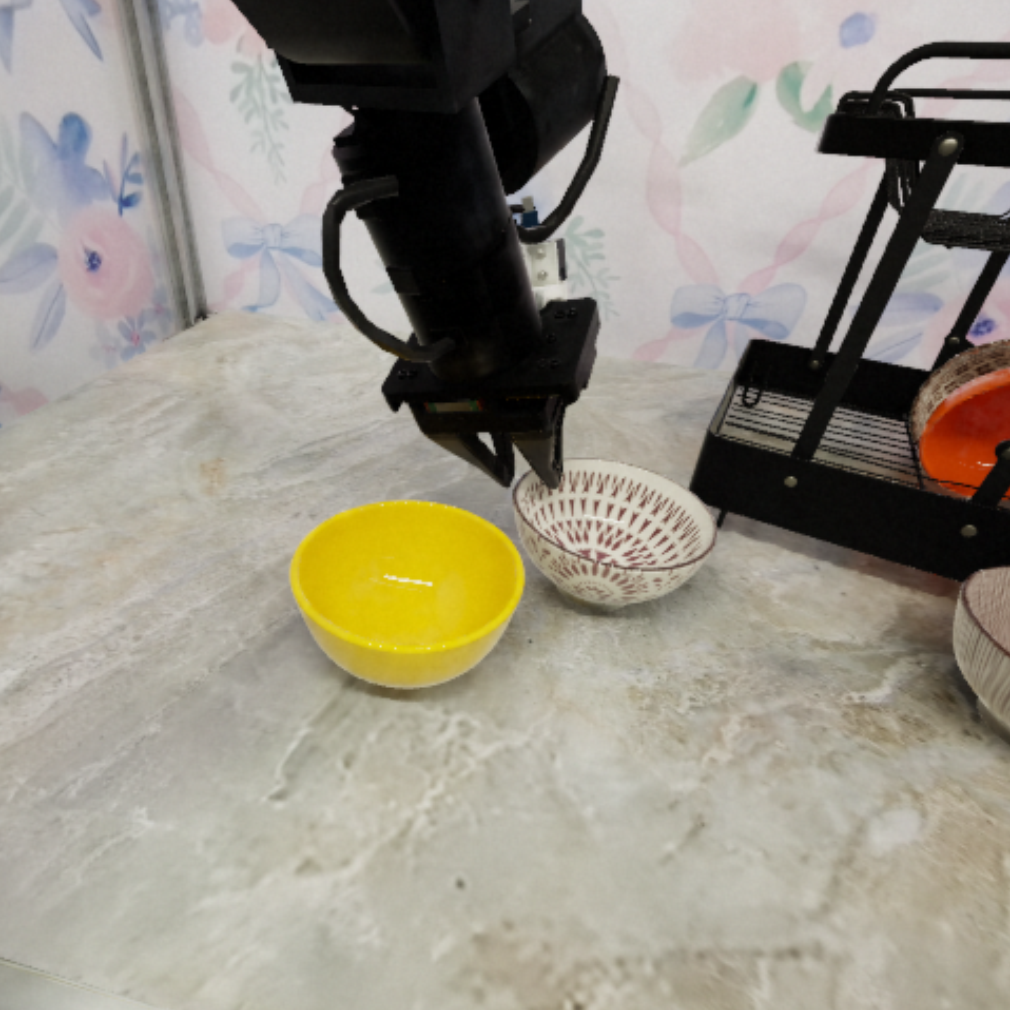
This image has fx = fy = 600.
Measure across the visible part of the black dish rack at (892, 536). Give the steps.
Real size: about 27.1 cm
Edge pixels: (902, 564), (910, 51)
Size in pixels = sqrt((910 - 902)^2 + (564 - 51)^2) = 513 px
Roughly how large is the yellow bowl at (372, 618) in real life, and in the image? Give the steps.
Real size: about 10.3 cm
Edge pixels: (293, 593), (522, 593)
Size in pixels = 522 - 293 = 229 px
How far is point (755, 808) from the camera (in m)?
0.257
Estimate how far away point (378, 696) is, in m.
0.294
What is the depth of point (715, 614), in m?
0.358
